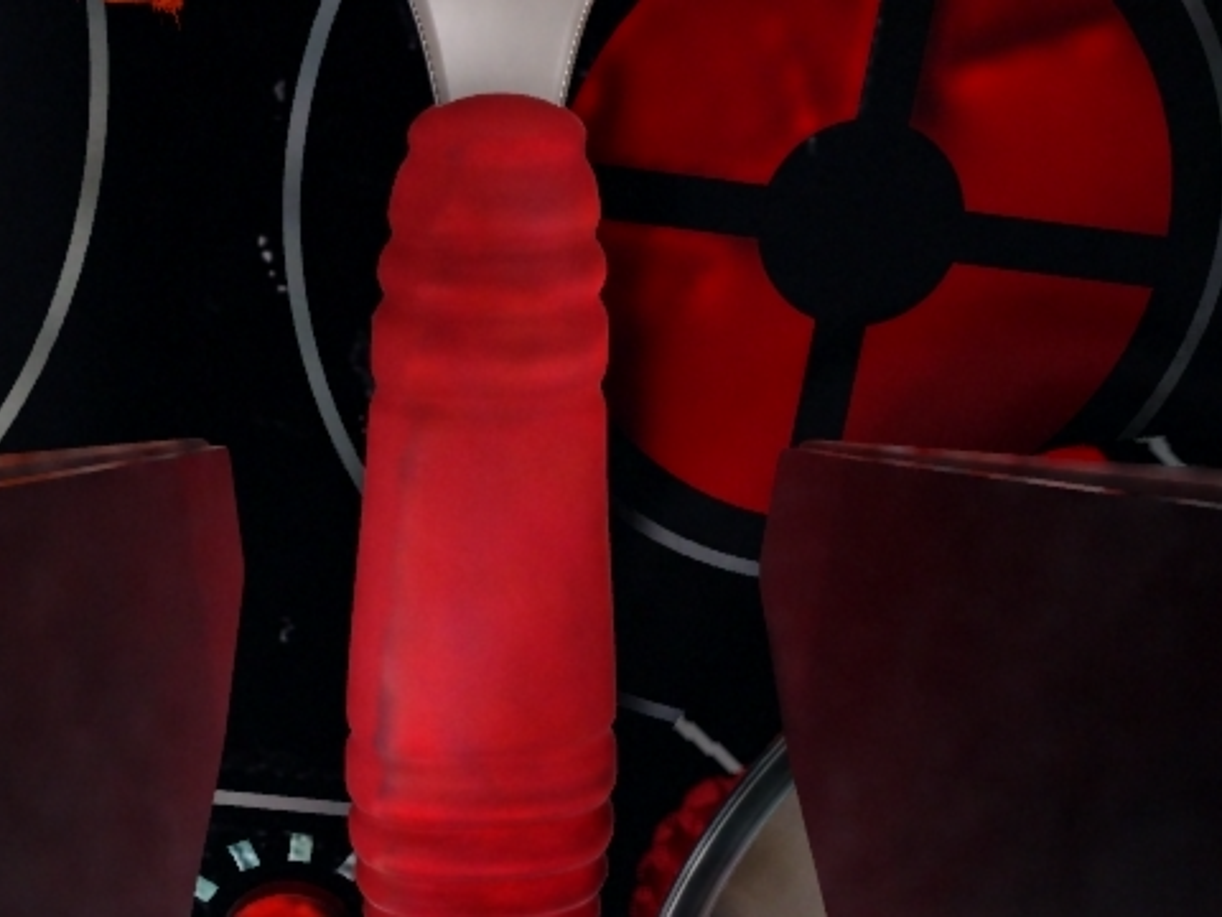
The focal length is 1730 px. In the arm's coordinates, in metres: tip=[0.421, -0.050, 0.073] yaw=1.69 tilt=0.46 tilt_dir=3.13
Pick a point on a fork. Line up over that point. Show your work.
Fork: pixel (482, 212)
Going straight down, the gripper lands at: (478, 405)
Gap right in the picture ≈ 0.001 m
Gap up in the picture ≈ 0.014 m
Picture right, in the arm's axes = (cos(yaw), sin(yaw)) = (cos(1.69), sin(1.69)) = (-0.119, 0.993)
Picture up, in the arm's axes = (-sin(yaw), cos(yaw)) = (-0.993, -0.119)
Move = gap right · picture right + gap up · picture up = 0.001 · (-0.119, 0.993) + 0.014 · (-0.993, -0.119) = (-0.014, -0.001) m
Goal = tip + move = (0.421, -0.050) + (-0.014, -0.001) = (0.407, -0.051) m
Length of the move = √((-0.014)² + (-0.001)²) = 0.014 m
Lined up already (within 0.02 m)? 0.014 < 0.02, so yes
